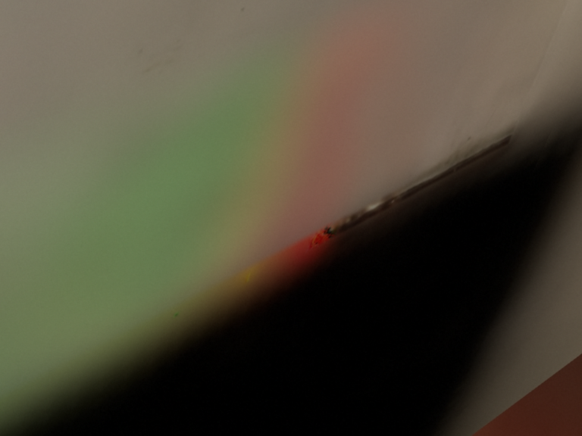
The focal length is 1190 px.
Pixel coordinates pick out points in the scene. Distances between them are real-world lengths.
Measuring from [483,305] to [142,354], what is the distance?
2.553 feet

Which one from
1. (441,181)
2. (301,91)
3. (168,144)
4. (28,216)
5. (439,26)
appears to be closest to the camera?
(28,216)

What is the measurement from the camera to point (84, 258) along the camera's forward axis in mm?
964

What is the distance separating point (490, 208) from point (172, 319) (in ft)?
1.854

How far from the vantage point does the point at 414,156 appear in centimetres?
127.9

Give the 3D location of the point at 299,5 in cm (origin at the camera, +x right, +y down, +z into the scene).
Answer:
(0.7, -17.0, 94.9)

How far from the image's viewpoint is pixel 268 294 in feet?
4.089

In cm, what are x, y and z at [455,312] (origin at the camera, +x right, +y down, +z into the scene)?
(23.8, 13.7, 171.7)

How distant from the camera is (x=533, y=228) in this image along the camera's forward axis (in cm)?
171.7

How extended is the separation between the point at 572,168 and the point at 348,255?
19.38 inches

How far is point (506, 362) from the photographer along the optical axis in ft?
6.856

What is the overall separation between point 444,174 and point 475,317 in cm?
48.4

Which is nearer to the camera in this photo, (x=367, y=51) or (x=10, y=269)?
(x=10, y=269)

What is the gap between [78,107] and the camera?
839mm

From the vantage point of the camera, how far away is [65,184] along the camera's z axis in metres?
0.885

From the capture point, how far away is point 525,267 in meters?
1.812

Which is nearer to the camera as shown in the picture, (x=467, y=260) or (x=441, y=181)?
(x=441, y=181)

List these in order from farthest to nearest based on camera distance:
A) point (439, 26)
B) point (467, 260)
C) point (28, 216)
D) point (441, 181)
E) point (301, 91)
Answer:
point (467, 260) → point (441, 181) → point (439, 26) → point (301, 91) → point (28, 216)

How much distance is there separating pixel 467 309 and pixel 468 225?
0.256 m

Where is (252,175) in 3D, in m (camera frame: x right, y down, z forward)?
(-0.034, -0.038, 1.067)

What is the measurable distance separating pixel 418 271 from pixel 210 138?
588mm

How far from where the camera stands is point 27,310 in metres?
0.955

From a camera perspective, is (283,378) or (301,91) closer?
(301,91)
